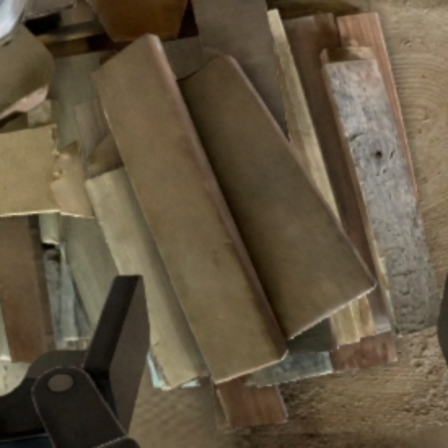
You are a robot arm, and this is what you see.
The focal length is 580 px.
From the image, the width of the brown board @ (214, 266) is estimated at 0.058 metres.
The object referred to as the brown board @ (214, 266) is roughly 0.248 metres long.
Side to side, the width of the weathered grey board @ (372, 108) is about 0.046 metres.
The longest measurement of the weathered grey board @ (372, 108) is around 0.229 metres.
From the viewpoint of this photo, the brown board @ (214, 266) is 0.402 metres away.
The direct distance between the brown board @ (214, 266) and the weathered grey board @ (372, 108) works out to 0.183 metres.
